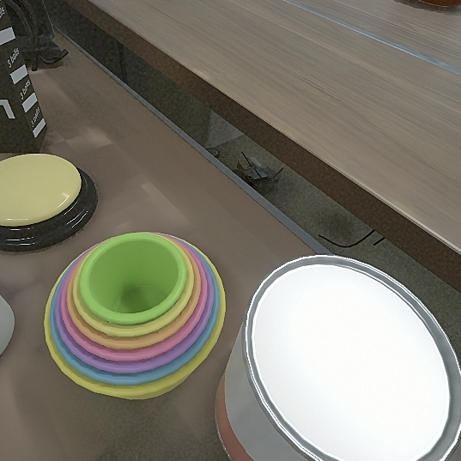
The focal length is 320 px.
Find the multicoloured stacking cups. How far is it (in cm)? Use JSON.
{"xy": [146, 267], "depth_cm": 16.3}
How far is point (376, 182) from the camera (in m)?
0.217
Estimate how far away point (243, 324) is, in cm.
9.6
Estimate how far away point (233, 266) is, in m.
0.222
